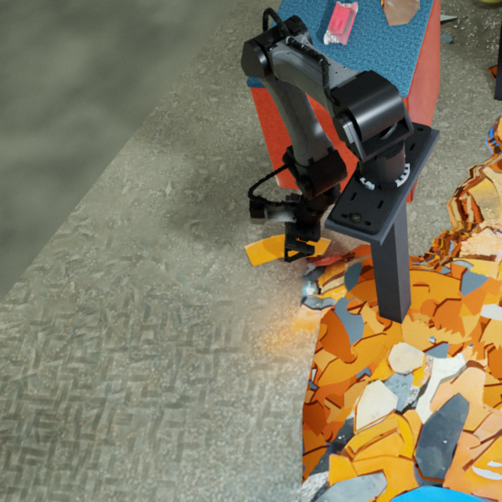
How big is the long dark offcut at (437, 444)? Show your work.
Real size ≈ 14.6 cm
Endpoints: (426, 477), (454, 395)
Size in pixels = √((454 − 426)² + (477 − 395)²) = 87 px
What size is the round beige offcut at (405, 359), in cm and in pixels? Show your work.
Real size ≈ 5.7 cm
Endpoints: (390, 352), (419, 367)
Size in pixels = √((419 − 390)² + (367 − 352)²) = 33 px
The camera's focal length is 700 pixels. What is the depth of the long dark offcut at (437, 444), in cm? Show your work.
Depth = focal length × real size ÷ size in pixels = 700 × 14.6 ÷ 87 = 117.5 cm
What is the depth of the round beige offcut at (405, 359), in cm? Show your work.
Depth = focal length × real size ÷ size in pixels = 700 × 5.7 ÷ 33 = 120.9 cm
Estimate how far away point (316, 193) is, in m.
1.234
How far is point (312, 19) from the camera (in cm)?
136.6
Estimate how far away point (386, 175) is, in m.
0.937
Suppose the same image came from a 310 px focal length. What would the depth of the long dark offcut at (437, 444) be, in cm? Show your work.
Depth = focal length × real size ÷ size in pixels = 310 × 14.6 ÷ 87 = 52.0 cm
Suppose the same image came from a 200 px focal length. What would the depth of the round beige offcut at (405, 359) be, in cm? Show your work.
Depth = focal length × real size ÷ size in pixels = 200 × 5.7 ÷ 33 = 34.5 cm
